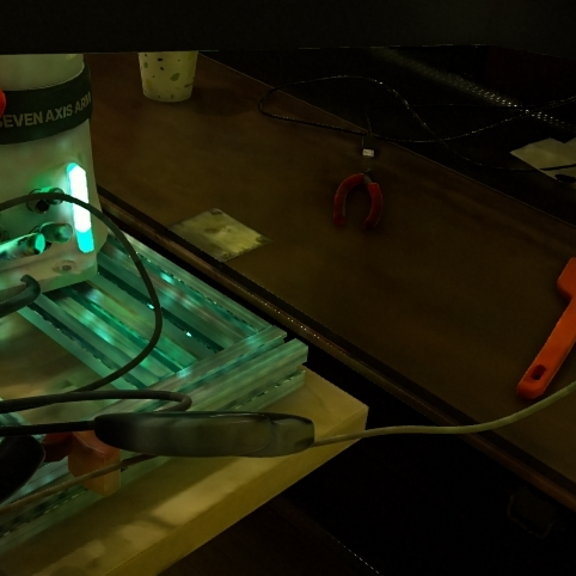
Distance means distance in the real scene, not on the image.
The estimated distance from the point at (443, 53) to the point at (355, 521) is 27.3 inches.
Along the camera's viewing axis, the usb cable at (369, 145) is 42.9 inches out.
The estimated distance from the point at (40, 516) to the usb cable at (369, 145) is 25.1 inches.
The direct distance between the point at (135, 152) and the point at (0, 37) works out to 34.5 inches.
The depth of the point at (355, 521) is 55.4 inches.
The distance from the camera to the point at (0, 37) is 7.4 inches.
